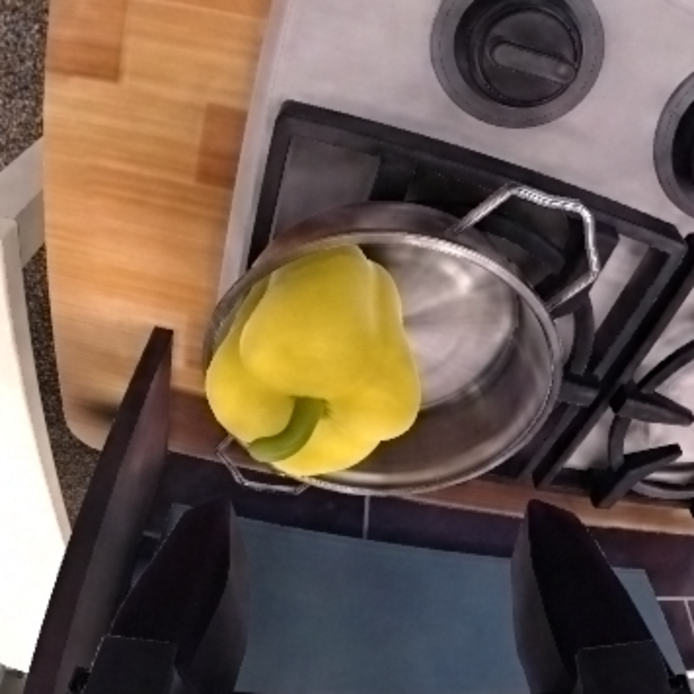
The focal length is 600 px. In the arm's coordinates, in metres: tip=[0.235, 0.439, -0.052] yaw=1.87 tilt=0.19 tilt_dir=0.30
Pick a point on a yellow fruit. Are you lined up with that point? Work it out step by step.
Yellow fruit: pixel (299, 390)
Going straight down, the gripper lands at: (382, 433)
Gap right in the image: about -0.018 m
Gap up in the image: about 0.011 m
Image right, in the arm's axes = (cos(yaw), sin(yaw)) = (cos(1.87), sin(1.87)) = (-0.295, 0.956)
Image up, in the arm's axes = (-sin(yaw), cos(yaw)) = (-0.956, -0.295)
Move = gap right * image right + gap up * image up = -0.018 * (-0.295, 0.956) + 0.011 * (-0.956, -0.295) = (-0.005, -0.020) m
New position = tip + move = (0.235, 0.439) + (-0.005, -0.020) = (0.230, 0.419) m
Length of the move = sqrt((-0.005)^2 + (-0.020)^2) = 0.021 m
Lined up (within 0.02 m)? 0.021 >= 0.02, so no
